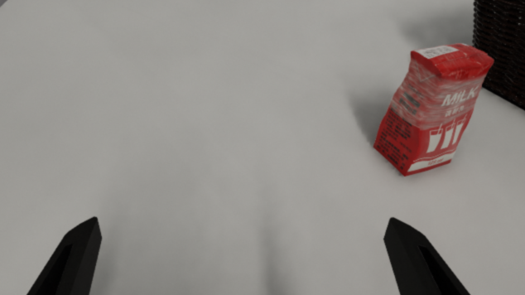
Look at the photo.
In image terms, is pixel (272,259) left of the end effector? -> no
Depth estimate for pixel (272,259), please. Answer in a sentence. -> The depth is 24.8 cm.
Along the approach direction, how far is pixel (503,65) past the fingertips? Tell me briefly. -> About 24.7 cm along the axis.
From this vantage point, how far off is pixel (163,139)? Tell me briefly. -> Estimated at 32.5 cm.
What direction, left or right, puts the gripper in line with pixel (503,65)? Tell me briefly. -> Right for pixel (503,65).
